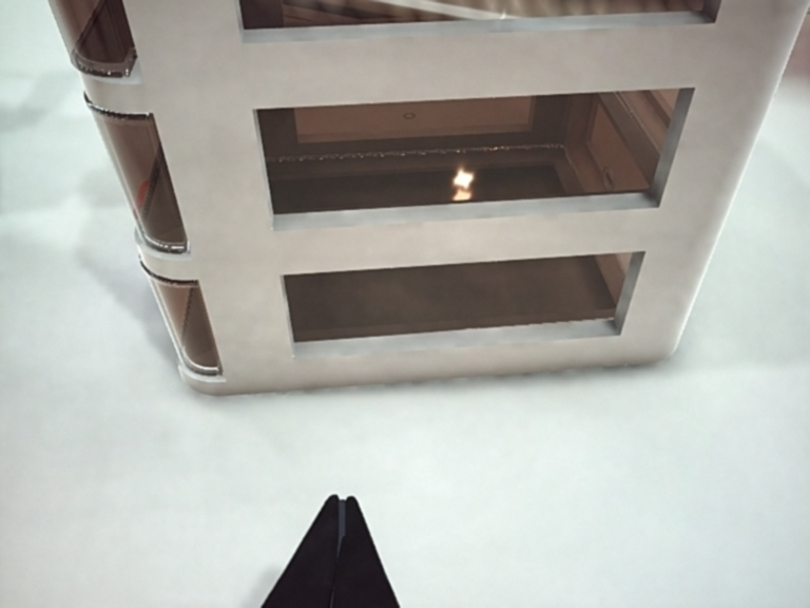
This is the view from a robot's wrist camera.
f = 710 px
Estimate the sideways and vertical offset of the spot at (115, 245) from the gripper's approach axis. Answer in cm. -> 10.2 centimetres left, then 3.4 centimetres down.
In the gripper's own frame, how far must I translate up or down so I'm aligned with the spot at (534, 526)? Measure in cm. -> 6.5 centimetres down.
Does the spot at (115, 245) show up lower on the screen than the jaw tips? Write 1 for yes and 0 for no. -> 0.
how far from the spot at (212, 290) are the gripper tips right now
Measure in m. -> 0.104 metres.
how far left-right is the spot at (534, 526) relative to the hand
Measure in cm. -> 4.6 centimetres right.
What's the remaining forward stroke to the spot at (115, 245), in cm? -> 18.2 centimetres.
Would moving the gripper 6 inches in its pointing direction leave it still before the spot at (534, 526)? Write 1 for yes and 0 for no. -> 0
